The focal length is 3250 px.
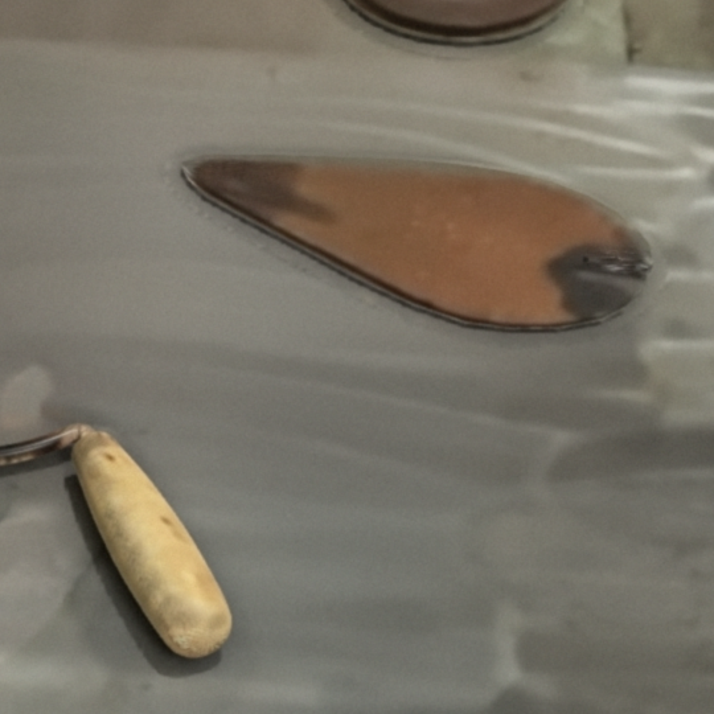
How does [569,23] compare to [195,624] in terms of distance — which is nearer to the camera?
[195,624]

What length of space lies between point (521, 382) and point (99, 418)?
0.647 ft

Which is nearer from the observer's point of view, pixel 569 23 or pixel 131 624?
pixel 131 624

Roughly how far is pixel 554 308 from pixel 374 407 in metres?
0.11

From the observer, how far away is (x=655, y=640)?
4.535 ft

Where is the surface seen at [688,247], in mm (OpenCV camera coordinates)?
(163, -54, 1595)

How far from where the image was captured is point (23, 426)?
1.46 m

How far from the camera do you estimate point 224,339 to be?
59.78 inches

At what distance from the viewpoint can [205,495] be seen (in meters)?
1.44

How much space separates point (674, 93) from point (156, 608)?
49.4 centimetres

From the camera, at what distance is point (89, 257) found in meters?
1.56

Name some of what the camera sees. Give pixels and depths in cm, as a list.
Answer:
- orange-brown teardrop plate (381,234): 158.1 cm

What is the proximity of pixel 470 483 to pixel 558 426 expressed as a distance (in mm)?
59

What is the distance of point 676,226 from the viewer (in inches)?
63.30

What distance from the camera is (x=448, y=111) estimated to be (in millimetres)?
1670

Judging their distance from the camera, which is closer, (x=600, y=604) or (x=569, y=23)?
(x=600, y=604)

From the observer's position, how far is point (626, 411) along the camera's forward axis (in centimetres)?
149.7

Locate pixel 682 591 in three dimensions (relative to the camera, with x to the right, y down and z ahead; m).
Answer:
(0.141, 0.102, 1.407)
